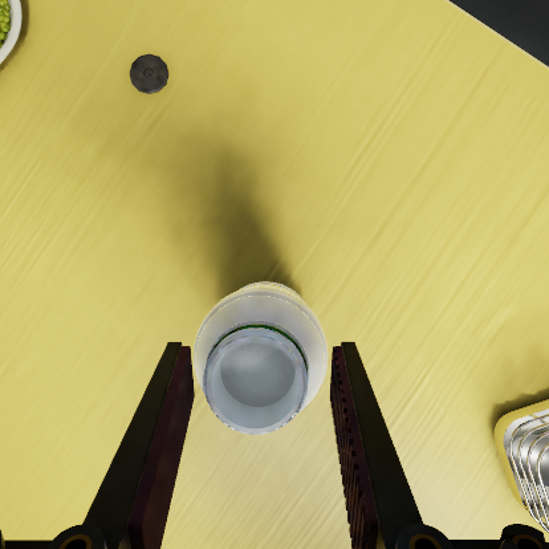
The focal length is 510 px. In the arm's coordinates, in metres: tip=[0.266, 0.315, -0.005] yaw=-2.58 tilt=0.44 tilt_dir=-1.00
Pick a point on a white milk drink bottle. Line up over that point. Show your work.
White milk drink bottle: at (239, 362)
Spot straight below the gripper: (263, 361)
Offset right in the image ≈ -0.009 m
Offset up in the image ≈ -0.001 m
Image right, in the arm's axes = (cos(yaw), sin(yaw)) = (cos(-2.58), sin(-2.58)) = (-0.846, -0.533)
Image up, in the arm's axes = (-sin(yaw), cos(yaw)) = (0.533, -0.846)
Move = offset right × image right + offset up × image up = -0.009 × (-0.846, -0.533) + (-0.001) × (0.533, -0.846) = (0.007, 0.006) m
Goal = tip + move = (0.266, 0.315) + (0.007, 0.006) = (0.273, 0.321) m
Distance to move = √(0.007² + 0.006²) = 0.009 m
Lined up before the move (within 0.02 m)? 0.009 < 0.02, so yes
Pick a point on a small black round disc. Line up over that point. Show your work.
Small black round disc: at (155, 72)
Spot straight below the gripper: (263, 361)
Offset right in the image ≈ -0.078 m
Offset up in the image ≈ 0.172 m
Image right, in the arm's axes = (cos(yaw), sin(yaw)) = (cos(-2.58), sin(-2.58)) = (-0.846, -0.533)
Image up, in the arm's axes = (-sin(yaw), cos(yaw)) = (0.533, -0.846)
Move = offset right × image right + offset up × image up = -0.078 × (-0.846, -0.533) + 0.172 × (0.533, -0.846) = (0.158, -0.104) m
Goal = tip + move = (0.266, 0.315) + (0.158, -0.104) = (0.424, 0.211) m
Distance to move = √(0.158² + (-0.104)²) = 0.189 m
Lined up before the move (within 0.02 m)? 0.189 ≥ 0.02, so no
